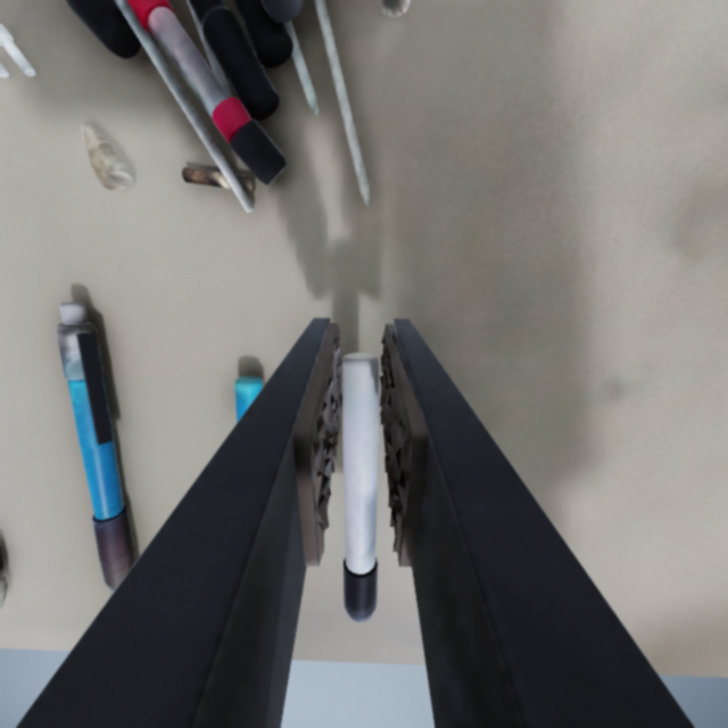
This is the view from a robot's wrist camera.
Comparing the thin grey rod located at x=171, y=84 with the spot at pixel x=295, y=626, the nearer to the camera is the spot at pixel x=295, y=626.
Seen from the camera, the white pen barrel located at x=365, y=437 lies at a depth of 8.2 cm.
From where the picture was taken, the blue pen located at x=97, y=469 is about 12.0 cm away.
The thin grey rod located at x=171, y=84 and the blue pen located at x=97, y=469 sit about 13.3 cm from each other.
